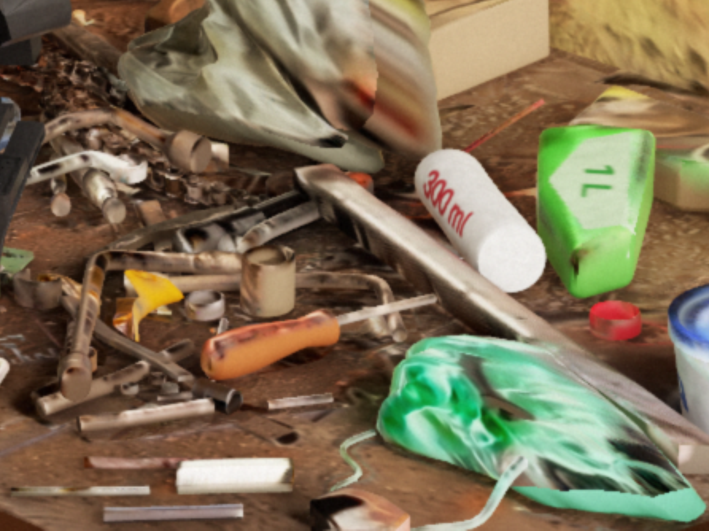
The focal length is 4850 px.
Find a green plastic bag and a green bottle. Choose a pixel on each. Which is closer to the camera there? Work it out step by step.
Green plastic bag: pixel (612, 463), depth ≈ 305.5 cm
Green bottle: pixel (584, 188), depth ≈ 339.7 cm
Comparison: 305.5 < 339.7
Answer: green plastic bag
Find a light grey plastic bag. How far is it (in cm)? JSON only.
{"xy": [266, 56], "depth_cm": 356.7}
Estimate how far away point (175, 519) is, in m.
3.05
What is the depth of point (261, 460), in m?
3.09
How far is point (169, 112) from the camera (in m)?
3.57
